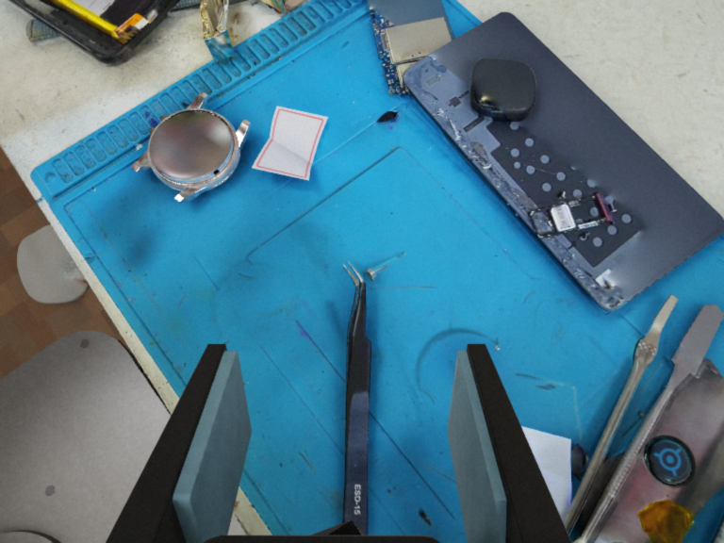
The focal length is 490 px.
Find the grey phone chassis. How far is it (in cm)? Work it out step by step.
Location: (643, 202)
Opposite edges: (458, 36), (667, 273)
Span in pixels = √((667 - 458)² + (273 - 36)²) = 316 px
True span ≈ 15.9 cm
Depth = focal length × true span / span in pixels = 490 × 15.9 / 316 = 24.7 cm
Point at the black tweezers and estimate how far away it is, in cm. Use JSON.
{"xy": [358, 501], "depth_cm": 19.6}
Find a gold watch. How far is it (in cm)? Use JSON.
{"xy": [222, 44], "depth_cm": 25.8}
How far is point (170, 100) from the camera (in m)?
0.263
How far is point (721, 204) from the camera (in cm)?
24.5
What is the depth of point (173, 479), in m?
0.085
